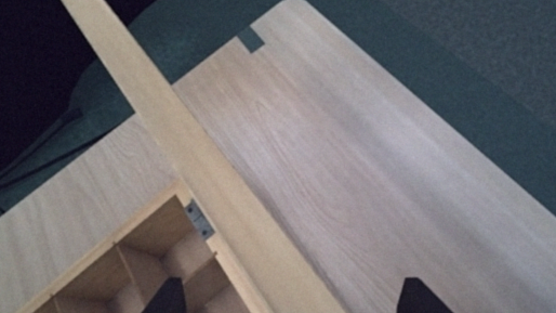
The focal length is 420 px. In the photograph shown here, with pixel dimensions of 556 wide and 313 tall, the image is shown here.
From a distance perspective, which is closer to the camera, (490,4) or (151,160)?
(151,160)

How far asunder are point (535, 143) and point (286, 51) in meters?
0.76

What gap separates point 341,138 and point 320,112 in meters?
0.04

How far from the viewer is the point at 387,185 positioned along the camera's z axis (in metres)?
0.38

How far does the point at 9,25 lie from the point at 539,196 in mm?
1504

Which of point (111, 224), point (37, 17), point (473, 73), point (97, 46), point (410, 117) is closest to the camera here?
point (97, 46)

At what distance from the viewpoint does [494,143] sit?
0.99 metres

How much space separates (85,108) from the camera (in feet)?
4.78

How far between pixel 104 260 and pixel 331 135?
0.24m

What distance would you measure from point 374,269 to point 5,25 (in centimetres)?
134.9

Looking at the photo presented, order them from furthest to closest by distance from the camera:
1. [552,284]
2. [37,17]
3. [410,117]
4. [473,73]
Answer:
[37,17] → [473,73] → [410,117] → [552,284]

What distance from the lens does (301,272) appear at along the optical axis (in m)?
0.07

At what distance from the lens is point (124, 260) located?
350 mm

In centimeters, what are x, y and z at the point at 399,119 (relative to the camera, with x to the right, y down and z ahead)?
(11.8, -3.6, 40.7)

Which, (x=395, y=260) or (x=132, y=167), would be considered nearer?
(x=395, y=260)

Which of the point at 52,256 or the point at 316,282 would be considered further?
the point at 52,256

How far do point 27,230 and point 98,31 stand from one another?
18.26 inches

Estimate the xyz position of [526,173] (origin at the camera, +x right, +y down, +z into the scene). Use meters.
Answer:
(0.557, 0.039, 0.947)

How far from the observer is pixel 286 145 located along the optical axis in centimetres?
43.3

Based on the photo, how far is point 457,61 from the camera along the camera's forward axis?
1108 millimetres

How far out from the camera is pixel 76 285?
0.36 meters

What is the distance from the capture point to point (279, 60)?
48.1 cm

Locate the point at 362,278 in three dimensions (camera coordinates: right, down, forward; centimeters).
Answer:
(7.3, 10.4, 35.8)
